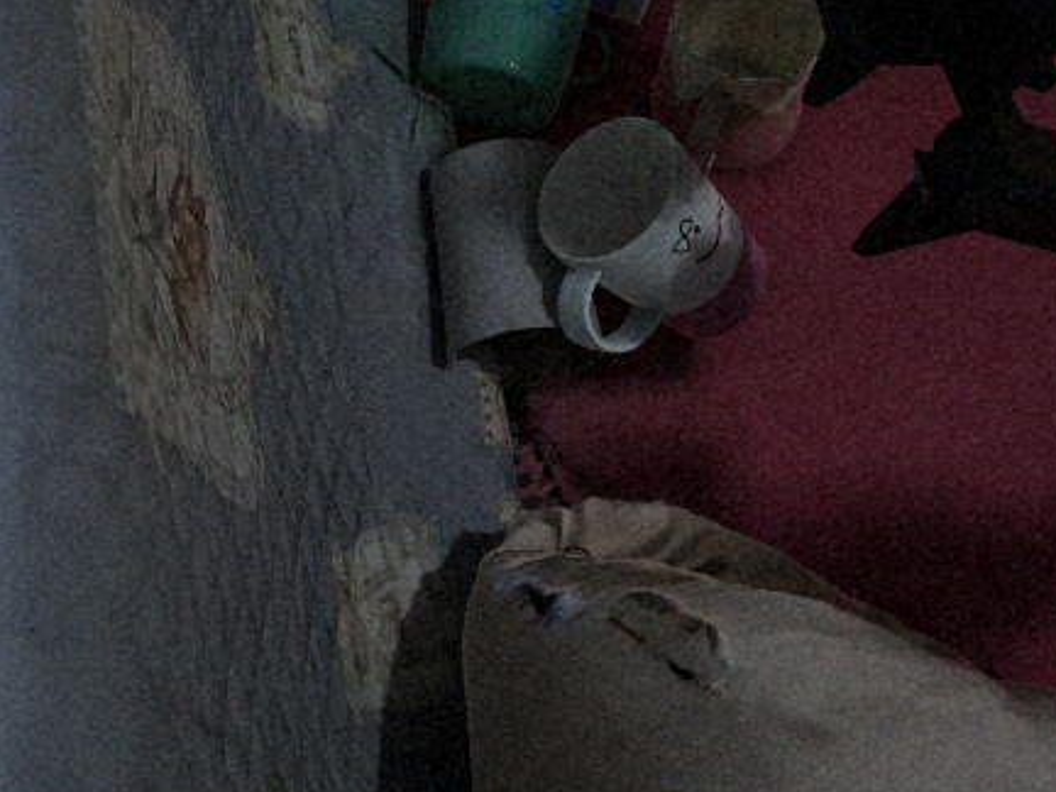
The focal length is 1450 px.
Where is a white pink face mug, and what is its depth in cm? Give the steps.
Location: (587, 201)
Edges: (622, 117), (671, 327)
Apparent size = √((671 − 622)² + (327 − 117)²) = 216 px
Physical size ≈ 11.1 cm
Distance from the camera = focal length × physical size / apparent size = 1450 × 11.1 / 216 = 74.5 cm
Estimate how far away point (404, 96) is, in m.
0.794
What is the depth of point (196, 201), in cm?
57.0
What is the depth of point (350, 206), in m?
0.742
